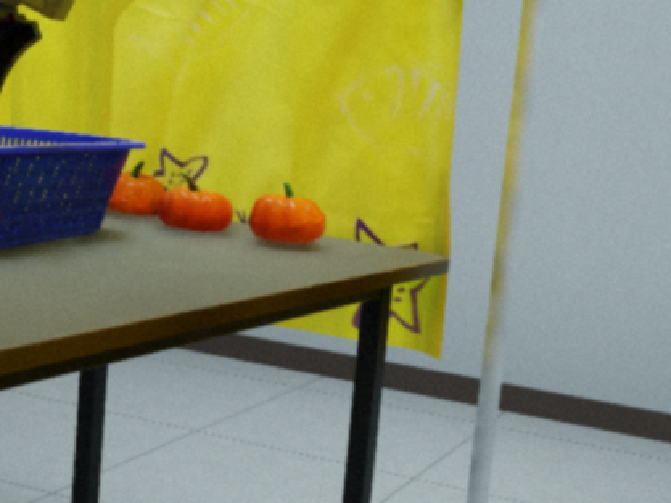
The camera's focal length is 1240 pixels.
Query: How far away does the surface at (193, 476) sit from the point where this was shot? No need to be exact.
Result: It's about 284 centimetres away.
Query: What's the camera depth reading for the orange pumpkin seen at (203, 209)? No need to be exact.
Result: 138 centimetres, roughly.
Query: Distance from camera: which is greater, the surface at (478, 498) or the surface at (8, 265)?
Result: The surface at (478, 498) is further away.
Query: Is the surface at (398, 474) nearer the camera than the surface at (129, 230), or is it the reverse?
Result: It's the surface at (129, 230).
